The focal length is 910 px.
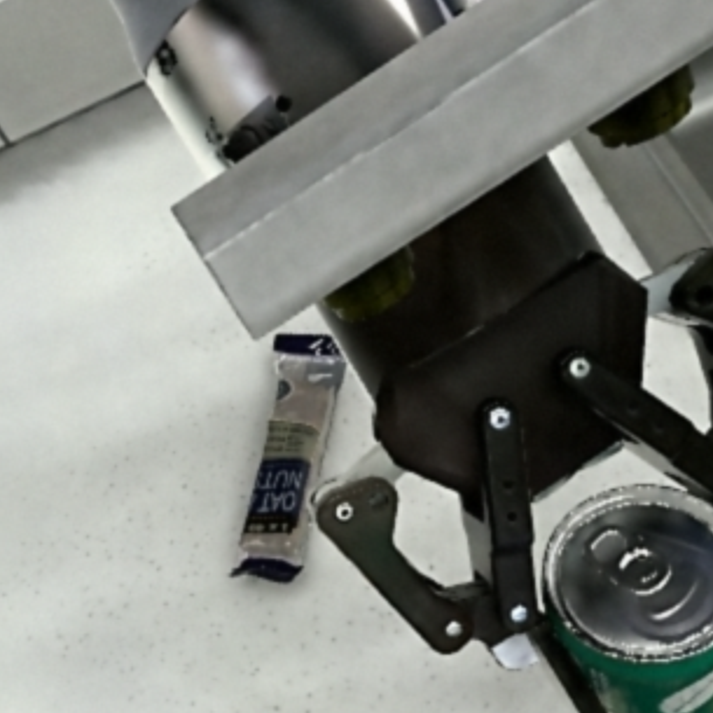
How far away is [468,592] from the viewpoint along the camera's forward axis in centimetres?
26.9

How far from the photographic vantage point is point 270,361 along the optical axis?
574 millimetres

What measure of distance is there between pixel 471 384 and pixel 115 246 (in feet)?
1.578

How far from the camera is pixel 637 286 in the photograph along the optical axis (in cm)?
26.5

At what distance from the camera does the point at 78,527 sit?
53.4 cm

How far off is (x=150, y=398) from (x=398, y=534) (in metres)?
0.198

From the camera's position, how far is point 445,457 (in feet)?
0.847

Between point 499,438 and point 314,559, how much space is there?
9.90 inches

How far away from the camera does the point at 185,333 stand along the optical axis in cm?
60.8

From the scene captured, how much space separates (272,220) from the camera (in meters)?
0.157

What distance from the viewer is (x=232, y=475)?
528 mm

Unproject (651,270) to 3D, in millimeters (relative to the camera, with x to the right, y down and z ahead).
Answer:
(160, -45, 540)

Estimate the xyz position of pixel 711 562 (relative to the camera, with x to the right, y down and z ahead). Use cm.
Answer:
(9.7, 5.7, 25.9)

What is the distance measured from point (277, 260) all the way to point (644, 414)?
138mm

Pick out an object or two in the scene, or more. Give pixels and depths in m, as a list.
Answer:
- wrapped snack bar (295, 442): 0.506 m
- drink can (667, 590): 0.256 m
